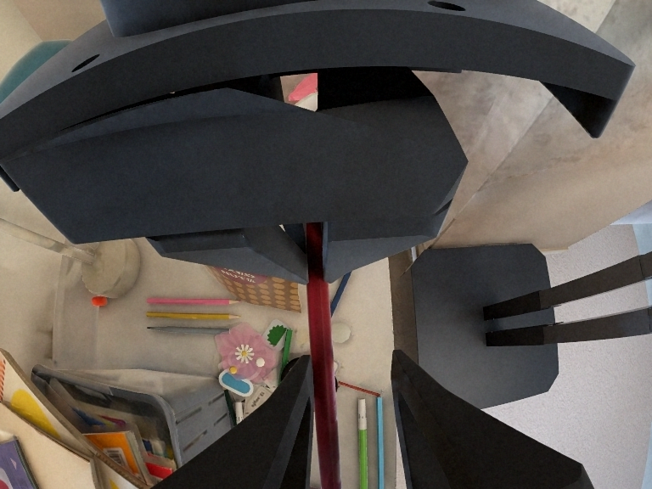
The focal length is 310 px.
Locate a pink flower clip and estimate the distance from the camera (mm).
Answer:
(250, 348), 353 mm

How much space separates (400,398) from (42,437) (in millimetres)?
276

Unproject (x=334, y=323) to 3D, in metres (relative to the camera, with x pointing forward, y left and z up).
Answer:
(0.378, -0.011, -0.099)

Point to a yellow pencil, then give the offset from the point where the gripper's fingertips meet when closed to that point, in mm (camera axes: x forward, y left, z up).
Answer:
[192,315], offset (279, 190, -53)

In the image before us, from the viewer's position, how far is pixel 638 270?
33.5 cm

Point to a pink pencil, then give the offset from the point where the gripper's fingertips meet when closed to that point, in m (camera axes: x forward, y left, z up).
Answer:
[167, 301], offset (0.286, 0.232, -0.038)

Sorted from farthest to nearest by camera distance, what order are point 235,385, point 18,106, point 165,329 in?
point 165,329
point 235,385
point 18,106

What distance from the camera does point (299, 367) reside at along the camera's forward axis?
8.9 centimetres

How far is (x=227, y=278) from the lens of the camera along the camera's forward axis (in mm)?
333

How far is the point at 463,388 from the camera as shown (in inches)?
36.08

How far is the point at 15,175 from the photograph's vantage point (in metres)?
0.03

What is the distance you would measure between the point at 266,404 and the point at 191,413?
0.23 metres

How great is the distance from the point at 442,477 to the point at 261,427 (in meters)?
0.06

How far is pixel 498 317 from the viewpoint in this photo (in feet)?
2.88

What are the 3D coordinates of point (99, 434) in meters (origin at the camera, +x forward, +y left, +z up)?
(0.164, 0.180, -0.151)

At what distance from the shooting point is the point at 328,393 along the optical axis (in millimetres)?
101

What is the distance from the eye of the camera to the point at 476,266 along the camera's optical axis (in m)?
1.05

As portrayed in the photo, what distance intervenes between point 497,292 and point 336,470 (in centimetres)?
111.8

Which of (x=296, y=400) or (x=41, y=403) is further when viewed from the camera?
(x=41, y=403)

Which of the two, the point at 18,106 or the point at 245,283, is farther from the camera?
the point at 245,283
